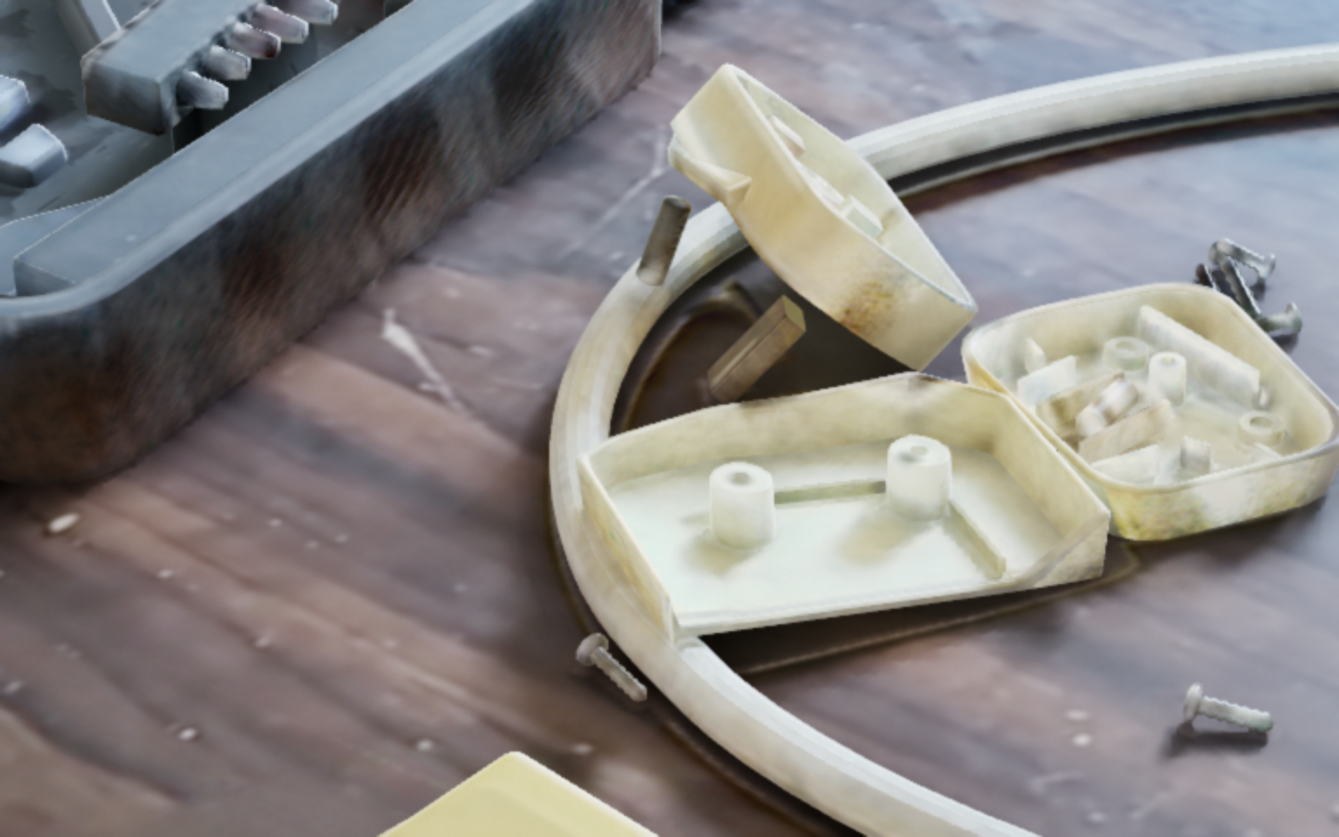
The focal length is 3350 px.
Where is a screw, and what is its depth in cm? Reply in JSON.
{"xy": [600, 656], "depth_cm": 43.6}
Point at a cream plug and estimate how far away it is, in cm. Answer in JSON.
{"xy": [813, 234], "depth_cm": 46.9}
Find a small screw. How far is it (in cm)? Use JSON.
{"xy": [1203, 701], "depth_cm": 42.4}
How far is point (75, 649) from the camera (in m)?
0.448
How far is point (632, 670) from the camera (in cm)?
44.0
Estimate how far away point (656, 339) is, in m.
0.506
